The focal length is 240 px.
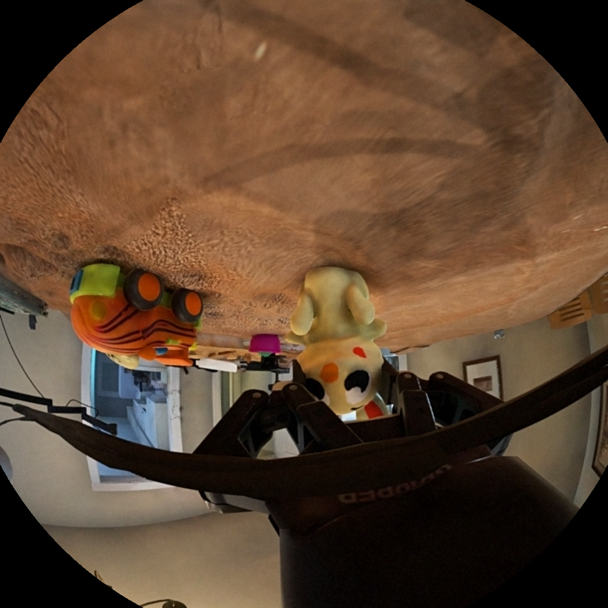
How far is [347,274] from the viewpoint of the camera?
0.159 meters

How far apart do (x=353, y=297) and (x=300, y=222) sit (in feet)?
0.207

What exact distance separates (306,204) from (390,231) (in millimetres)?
49

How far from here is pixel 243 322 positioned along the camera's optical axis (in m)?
0.286

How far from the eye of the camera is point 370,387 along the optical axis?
13.0cm

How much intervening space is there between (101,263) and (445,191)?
0.191 meters

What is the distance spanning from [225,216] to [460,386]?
14.1cm

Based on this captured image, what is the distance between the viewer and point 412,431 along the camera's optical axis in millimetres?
70

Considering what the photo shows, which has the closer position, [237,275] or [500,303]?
[237,275]

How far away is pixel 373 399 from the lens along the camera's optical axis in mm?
147

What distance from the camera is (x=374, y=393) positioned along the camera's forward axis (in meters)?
0.136

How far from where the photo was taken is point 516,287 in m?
0.182

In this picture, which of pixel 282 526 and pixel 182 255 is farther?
pixel 182 255

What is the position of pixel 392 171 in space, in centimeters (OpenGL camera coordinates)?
(3.1, 4.6, -7.0)

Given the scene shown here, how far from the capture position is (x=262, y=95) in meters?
0.043

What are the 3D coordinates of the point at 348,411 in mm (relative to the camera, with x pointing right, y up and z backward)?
(27, -66, -134)

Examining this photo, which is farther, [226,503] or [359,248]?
[359,248]
